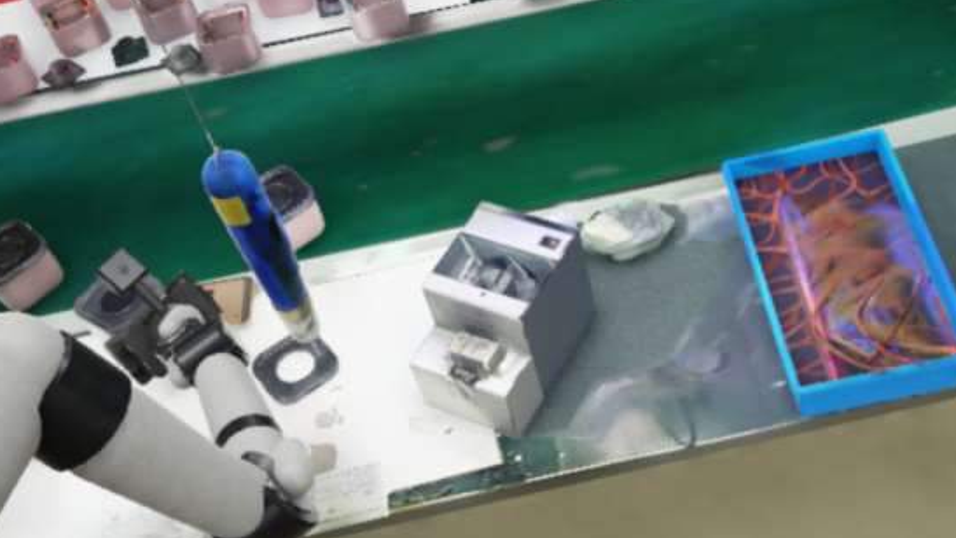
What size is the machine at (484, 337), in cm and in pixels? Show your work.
Actual size ≈ 24.5 cm
Opposite edges: (441, 408), (556, 221)
Size in pixels = √((556 − 441)² + (408 − 221)²) = 220 px
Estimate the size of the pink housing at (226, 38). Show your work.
Actual size ≈ 8.9 cm
Opposite edges: (197, 46), (258, 30)
Size in pixels = √((258 − 197)² + (46 − 30)²) = 63 px
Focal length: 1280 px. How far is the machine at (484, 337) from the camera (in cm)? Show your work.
Depth = focal length × actual size ÷ size in pixels = 1280 × 24.5 ÷ 220 = 142.5 cm
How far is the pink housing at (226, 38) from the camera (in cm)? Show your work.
Depth = focal length × actual size ÷ size in pixels = 1280 × 8.9 ÷ 63 = 180.8 cm
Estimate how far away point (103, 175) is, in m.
1.789
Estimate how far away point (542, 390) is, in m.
1.430
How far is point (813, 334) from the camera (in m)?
1.398
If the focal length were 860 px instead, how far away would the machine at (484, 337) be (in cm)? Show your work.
Depth = focal length × actual size ÷ size in pixels = 860 × 24.5 ÷ 220 = 95.8 cm
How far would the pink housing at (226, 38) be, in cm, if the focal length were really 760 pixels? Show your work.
Depth = focal length × actual size ÷ size in pixels = 760 × 8.9 ÷ 63 = 107.4 cm
